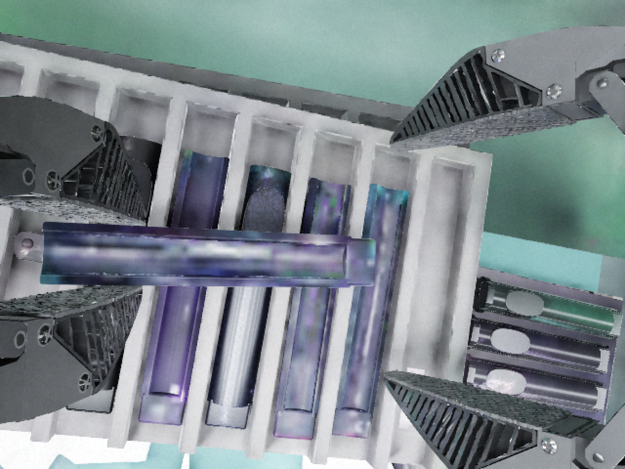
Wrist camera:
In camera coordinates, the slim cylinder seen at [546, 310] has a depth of forty-four centimetres.
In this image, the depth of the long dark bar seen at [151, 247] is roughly twenty centimetres.
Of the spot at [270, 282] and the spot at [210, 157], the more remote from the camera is the spot at [210, 157].
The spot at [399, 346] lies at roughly twenty-seven centimetres from the camera.
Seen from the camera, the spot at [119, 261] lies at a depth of twenty centimetres.
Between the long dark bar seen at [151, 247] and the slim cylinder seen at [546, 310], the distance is thirty-five centimetres.
